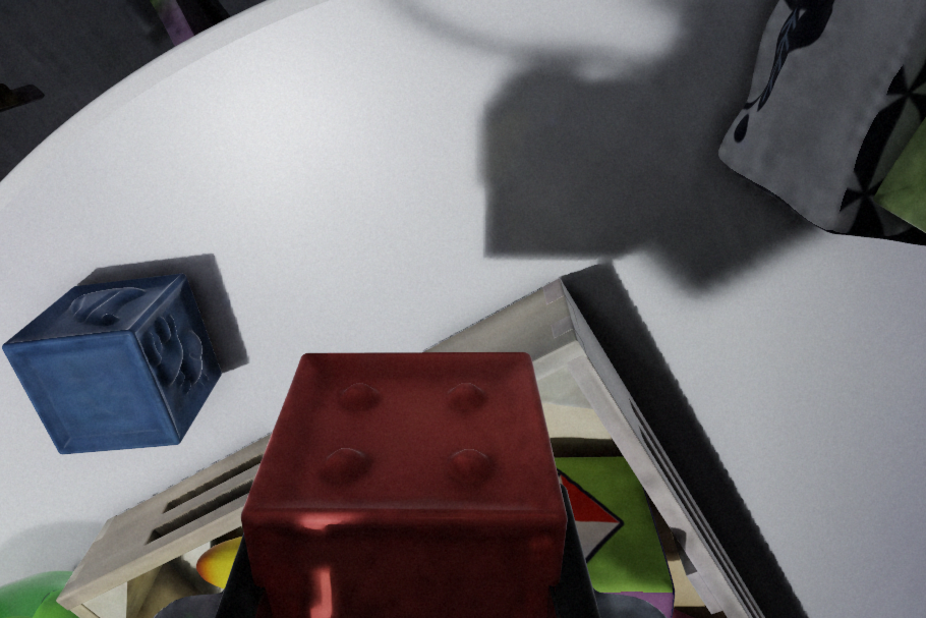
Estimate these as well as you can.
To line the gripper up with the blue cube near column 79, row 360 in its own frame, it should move 13.2 cm left and 3.0 cm down.
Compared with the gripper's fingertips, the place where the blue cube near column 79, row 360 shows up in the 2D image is higher.
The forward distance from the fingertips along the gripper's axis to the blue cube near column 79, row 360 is 10.8 cm.
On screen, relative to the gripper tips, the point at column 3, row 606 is lower.
